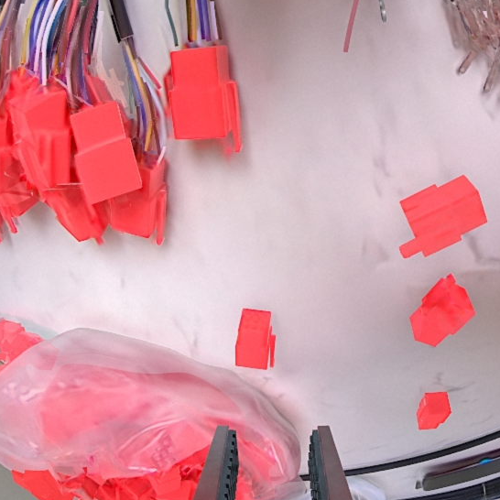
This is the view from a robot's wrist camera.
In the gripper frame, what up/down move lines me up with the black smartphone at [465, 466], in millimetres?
188 mm down
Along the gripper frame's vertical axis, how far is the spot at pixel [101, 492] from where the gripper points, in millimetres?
105 mm down
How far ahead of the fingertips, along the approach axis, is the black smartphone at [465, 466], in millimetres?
118 mm
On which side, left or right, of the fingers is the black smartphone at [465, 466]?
right
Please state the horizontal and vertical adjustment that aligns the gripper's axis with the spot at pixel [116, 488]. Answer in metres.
0.113 m to the left, 0.100 m down
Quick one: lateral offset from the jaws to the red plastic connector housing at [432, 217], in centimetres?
5.6 cm to the right
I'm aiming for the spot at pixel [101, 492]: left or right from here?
left
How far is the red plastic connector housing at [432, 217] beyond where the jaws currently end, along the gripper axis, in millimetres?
9 mm
